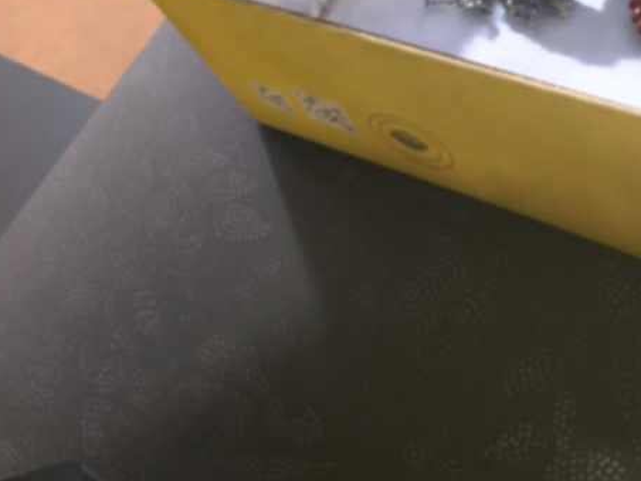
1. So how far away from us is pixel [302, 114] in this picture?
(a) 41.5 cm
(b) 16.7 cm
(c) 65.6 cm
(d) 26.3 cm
(a) 41.5 cm
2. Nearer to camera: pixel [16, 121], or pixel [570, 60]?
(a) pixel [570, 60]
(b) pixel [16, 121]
(a) pixel [570, 60]
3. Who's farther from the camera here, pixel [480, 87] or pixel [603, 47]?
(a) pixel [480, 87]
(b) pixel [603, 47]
(b) pixel [603, 47]
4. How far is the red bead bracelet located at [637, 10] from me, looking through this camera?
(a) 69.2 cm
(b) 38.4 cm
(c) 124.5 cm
(b) 38.4 cm
